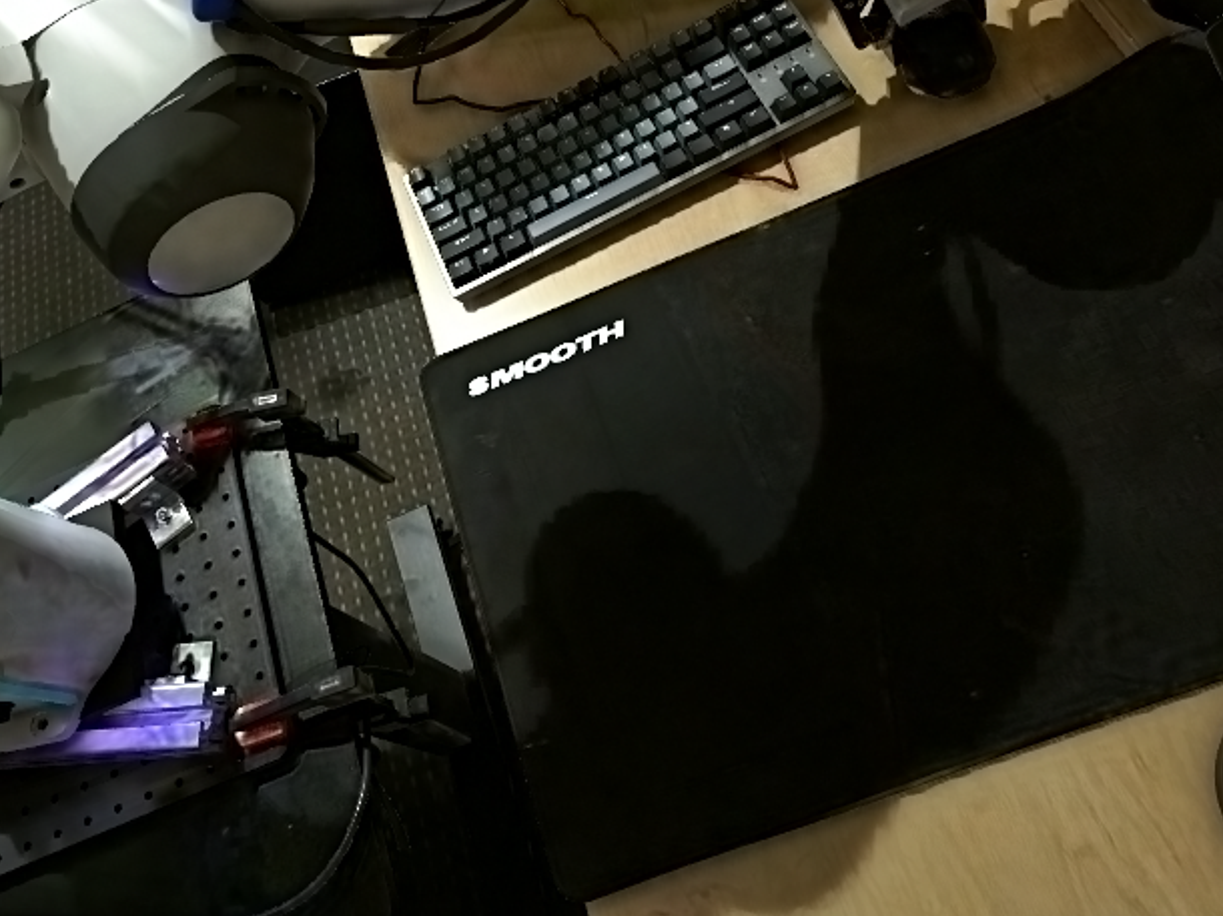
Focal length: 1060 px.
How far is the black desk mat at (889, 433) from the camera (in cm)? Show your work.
Real size ≈ 40.1 cm
Opposite edges: (809, 202), (1002, 755)
Size in pixels = sqrt((1002 - 809)^2 + (755 - 202)^2) = 586 px
Depth = focal length * real size / size in pixels = 1060 * 40.1 / 586 = 72.5 cm
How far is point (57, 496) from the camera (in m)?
0.860
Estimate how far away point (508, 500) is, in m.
0.775
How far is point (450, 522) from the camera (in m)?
1.623
